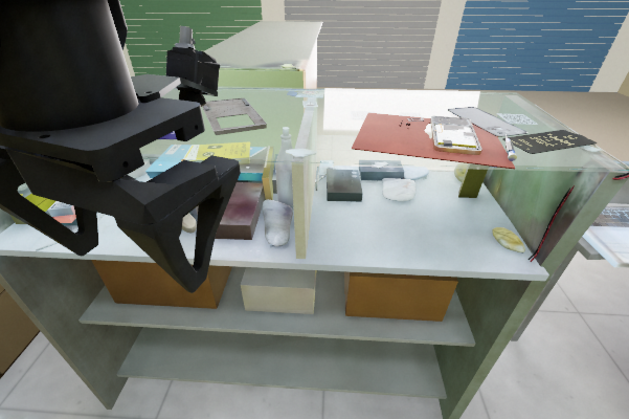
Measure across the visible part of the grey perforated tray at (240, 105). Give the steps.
Actual size: about 10.6 cm
Edge pixels: (207, 118), (256, 111)
Size in pixels = sqrt((256 - 207)^2 + (118 - 111)^2) = 49 px
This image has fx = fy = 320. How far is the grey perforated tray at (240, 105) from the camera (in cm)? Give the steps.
Distance = focal length * actual size / size in pixels = 320 * 10.6 / 49 = 69.2 cm
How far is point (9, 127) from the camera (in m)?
0.132
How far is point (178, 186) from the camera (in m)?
0.135
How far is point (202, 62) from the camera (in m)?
0.210
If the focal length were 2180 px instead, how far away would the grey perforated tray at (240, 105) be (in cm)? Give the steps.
Distance = focal length * actual size / size in pixels = 2180 * 10.6 / 49 = 471.6 cm
